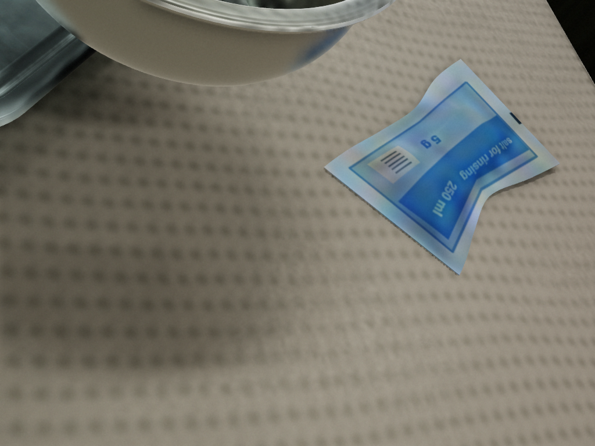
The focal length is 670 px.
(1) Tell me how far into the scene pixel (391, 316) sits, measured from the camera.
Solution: I'd say 29.5 cm.
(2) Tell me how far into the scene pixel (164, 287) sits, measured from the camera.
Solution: I'd say 26.0 cm.
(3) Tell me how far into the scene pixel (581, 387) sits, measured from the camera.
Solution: I'd say 31.5 cm.
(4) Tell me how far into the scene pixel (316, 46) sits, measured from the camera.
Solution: I'd say 19.6 cm.
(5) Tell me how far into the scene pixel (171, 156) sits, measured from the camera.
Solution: I'd say 29.6 cm.
